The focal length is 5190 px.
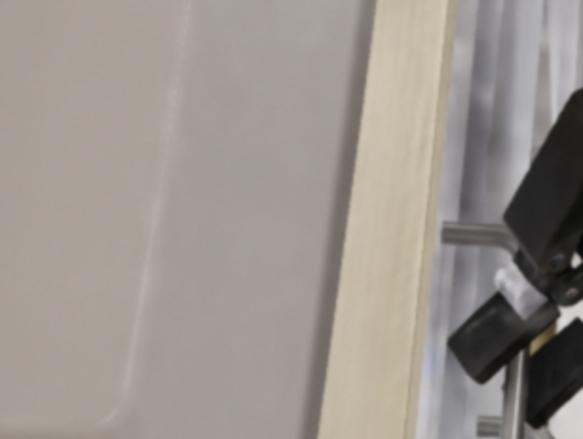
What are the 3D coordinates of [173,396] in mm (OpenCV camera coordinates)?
(-22, 34, 994)

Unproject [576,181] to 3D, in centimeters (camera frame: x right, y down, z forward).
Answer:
(9.5, -1.3, 172.5)

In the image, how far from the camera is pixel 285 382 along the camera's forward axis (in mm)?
1188

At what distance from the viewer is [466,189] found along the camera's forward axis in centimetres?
189.9

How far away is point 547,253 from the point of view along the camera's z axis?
1736mm

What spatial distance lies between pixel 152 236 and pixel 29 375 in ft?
0.118

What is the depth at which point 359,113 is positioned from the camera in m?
1.306

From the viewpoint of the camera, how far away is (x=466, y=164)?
1.905 meters

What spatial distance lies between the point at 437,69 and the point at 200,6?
716 millimetres

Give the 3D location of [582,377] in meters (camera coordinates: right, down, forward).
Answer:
(0.100, 0.054, 1.785)

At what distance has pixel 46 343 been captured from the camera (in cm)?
94.8

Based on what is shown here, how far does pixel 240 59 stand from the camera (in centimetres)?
105.4

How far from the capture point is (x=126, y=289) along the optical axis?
952mm

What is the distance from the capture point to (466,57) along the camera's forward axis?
1883mm
